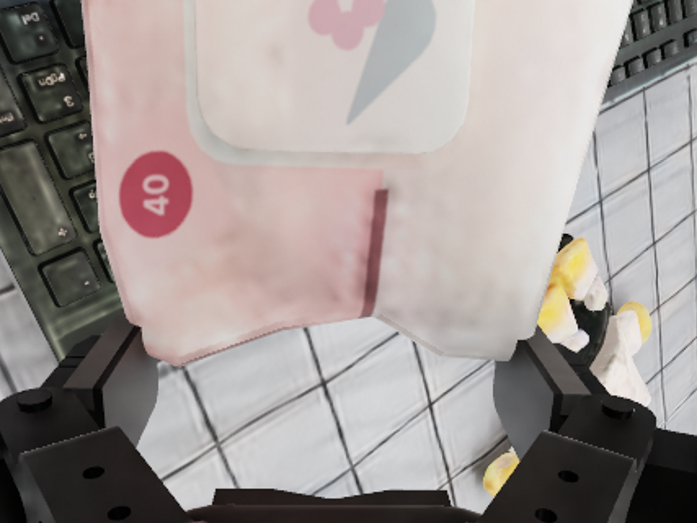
Depth estimate for point x=25, y=10, please. (in centimeters) Round it.
=> 21 cm.
Does the camera see point x=585, y=489 from a shorter distance than point x=688, y=311? Return a boolean.
=> True
Does point x=457, y=337 sit beyond the 6 cm mark from the camera? Return a boolean.
=> True
please estimate depth for point x=79, y=293
(in centimeters) Round it.
=> 23 cm.
Point x=230, y=332 and point x=622, y=358: which is further from the camera?
=> Point x=622, y=358.
